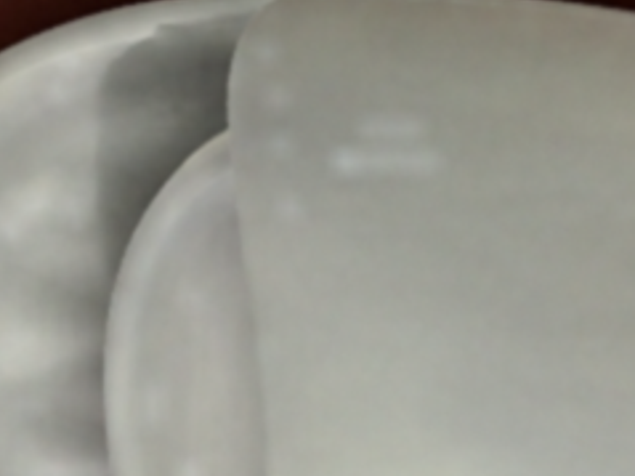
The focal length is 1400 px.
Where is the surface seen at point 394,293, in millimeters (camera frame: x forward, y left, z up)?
(128, -7, -5)

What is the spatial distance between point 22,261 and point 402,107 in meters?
0.056

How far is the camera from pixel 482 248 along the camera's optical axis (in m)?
0.124

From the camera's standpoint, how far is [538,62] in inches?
5.18

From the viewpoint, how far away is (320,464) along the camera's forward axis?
0.447 ft

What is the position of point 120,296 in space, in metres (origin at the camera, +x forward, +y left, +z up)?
(0.147, 0.020, -0.006)

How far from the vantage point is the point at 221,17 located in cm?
15.0

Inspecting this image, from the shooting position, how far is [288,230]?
0.131m

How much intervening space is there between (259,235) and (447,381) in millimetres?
22

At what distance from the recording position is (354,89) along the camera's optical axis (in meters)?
0.133

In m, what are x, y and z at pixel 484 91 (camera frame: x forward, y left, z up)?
(0.129, -0.016, 0.014)

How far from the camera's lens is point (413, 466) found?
5.24 inches

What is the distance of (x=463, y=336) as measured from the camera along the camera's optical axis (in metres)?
0.126

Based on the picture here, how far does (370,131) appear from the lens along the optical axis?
0.428 ft
